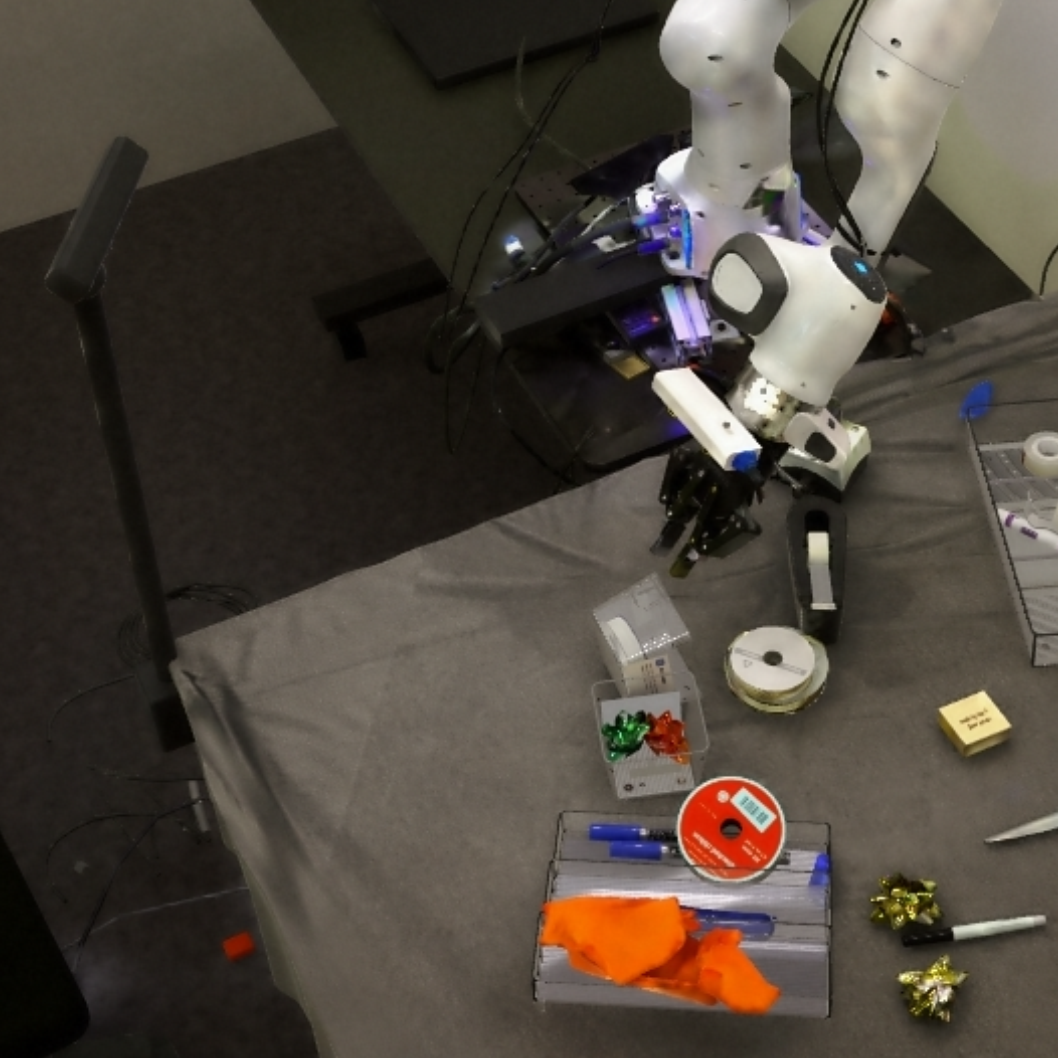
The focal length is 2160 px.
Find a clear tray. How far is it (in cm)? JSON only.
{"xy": [1054, 602], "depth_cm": 221.6}
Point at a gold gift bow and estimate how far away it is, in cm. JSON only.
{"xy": [908, 906], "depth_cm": 194.3}
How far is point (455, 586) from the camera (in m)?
2.278
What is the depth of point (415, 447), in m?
3.479
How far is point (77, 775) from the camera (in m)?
3.037
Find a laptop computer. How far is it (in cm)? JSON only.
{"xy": [441, 7], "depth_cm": 303.8}
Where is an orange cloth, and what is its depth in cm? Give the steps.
Pixel: (711, 966)
Edges: (545, 916), (753, 966)
Size in pixels = √((753 - 545)² + (966 - 916)²) = 214 px
Actual size ≈ 18.2 cm
Distance from the camera = focal length · actual size / size in pixels = 2160 · 18.2 / 214 = 183.7 cm
